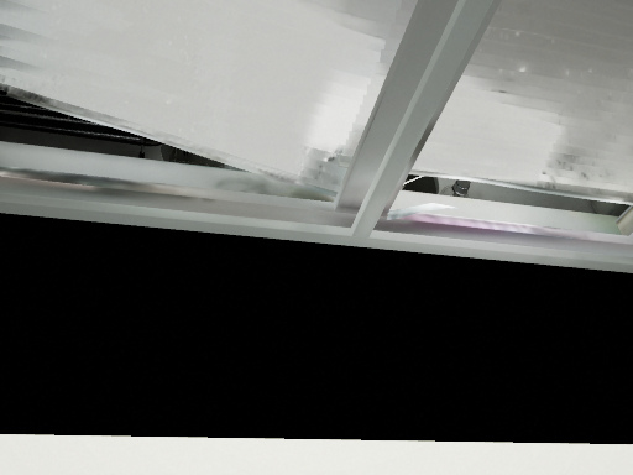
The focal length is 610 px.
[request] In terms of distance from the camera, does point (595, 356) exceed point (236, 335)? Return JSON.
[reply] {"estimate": true}
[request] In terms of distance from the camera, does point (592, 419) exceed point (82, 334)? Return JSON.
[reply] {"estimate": true}
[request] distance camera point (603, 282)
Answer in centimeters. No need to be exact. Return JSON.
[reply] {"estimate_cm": 134}
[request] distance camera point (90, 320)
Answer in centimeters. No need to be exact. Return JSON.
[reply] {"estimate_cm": 132}
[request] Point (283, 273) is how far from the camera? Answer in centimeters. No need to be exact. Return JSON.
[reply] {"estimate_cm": 123}
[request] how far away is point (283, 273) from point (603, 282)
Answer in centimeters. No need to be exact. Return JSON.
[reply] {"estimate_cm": 71}
